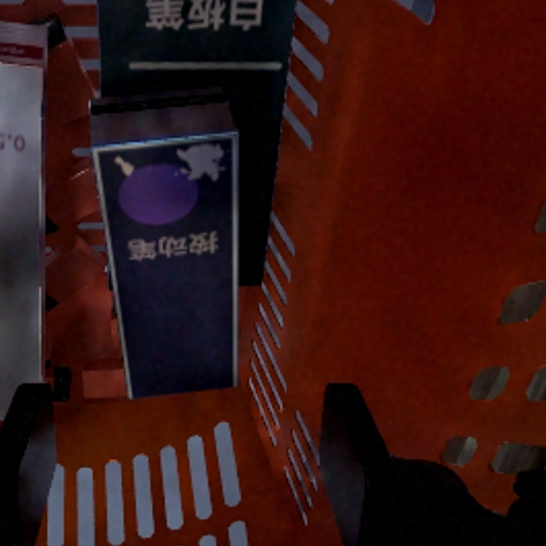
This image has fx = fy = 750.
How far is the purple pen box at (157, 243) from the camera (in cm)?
29.3
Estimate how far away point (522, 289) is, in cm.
22.7
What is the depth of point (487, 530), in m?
0.12
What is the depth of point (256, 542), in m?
0.39
